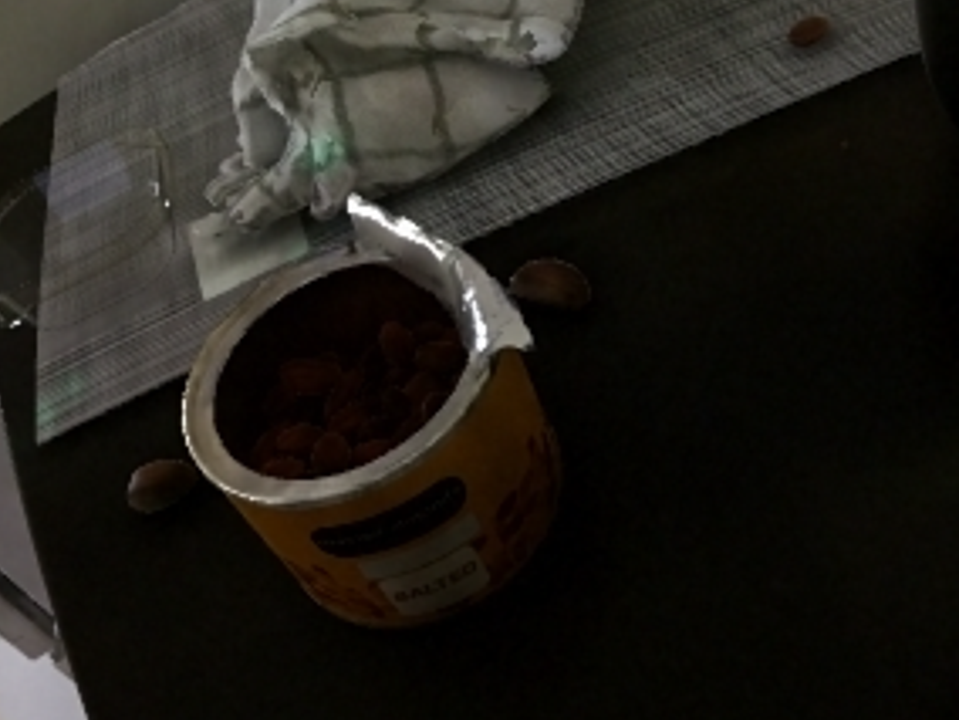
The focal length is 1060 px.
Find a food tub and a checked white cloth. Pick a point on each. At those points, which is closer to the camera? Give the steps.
Food tub: pixel (454, 481), depth ≈ 23.9 cm
Checked white cloth: pixel (390, 5), depth ≈ 38.5 cm
Comparison: 23.9 < 38.5
Closer: food tub
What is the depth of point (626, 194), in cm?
36.6
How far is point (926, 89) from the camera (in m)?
0.369
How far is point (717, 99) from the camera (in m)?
0.387
